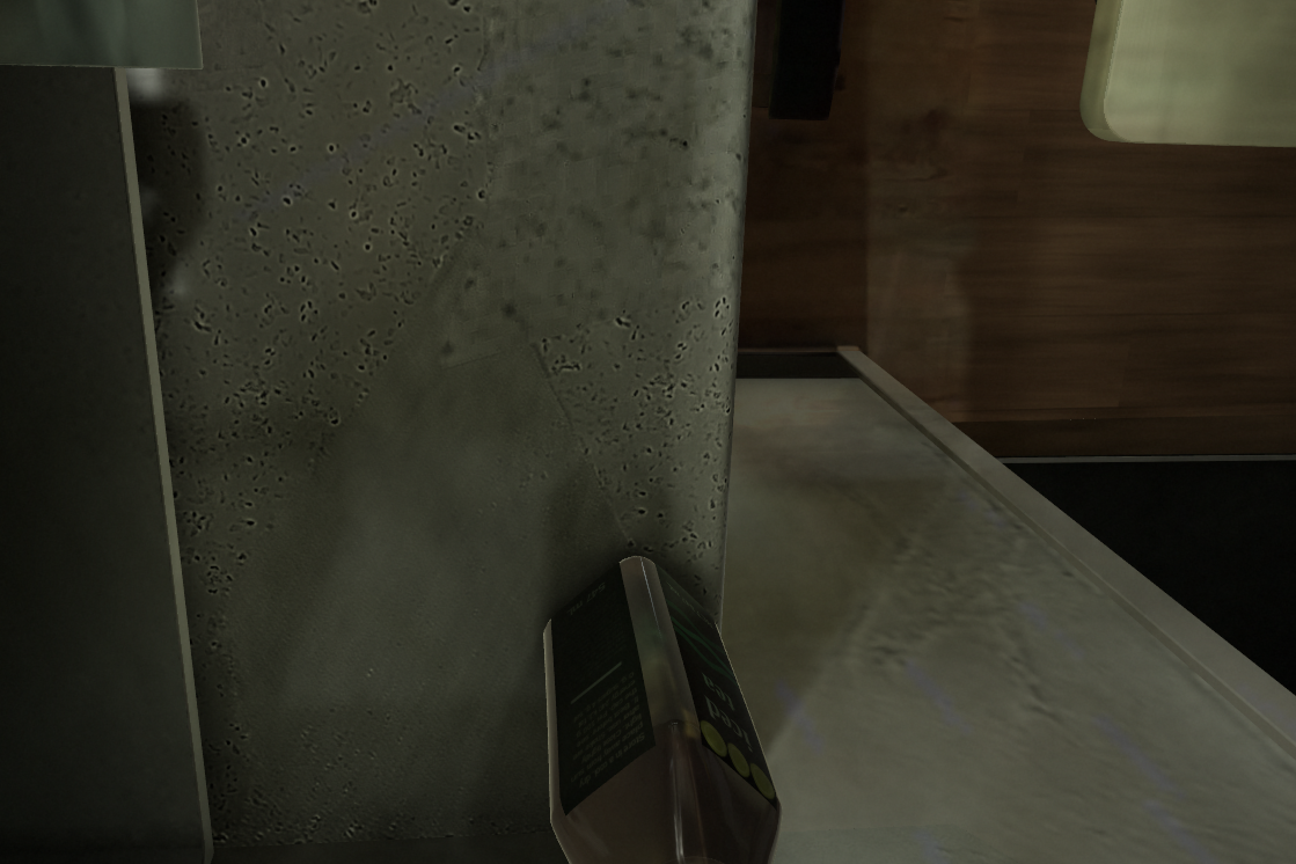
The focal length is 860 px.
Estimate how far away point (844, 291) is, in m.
1.279
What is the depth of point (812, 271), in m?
1.266
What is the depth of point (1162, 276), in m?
1.314
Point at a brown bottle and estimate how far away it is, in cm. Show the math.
Pixel: (649, 707)
Edges: (569, 863), (777, 791)
Apparent size = √((777 - 569)² + (863 - 791)²) = 220 px
Physical size ≈ 7.5 cm
Distance = focal length × physical size / apparent size = 860 × 7.5 / 220 = 29.3 cm
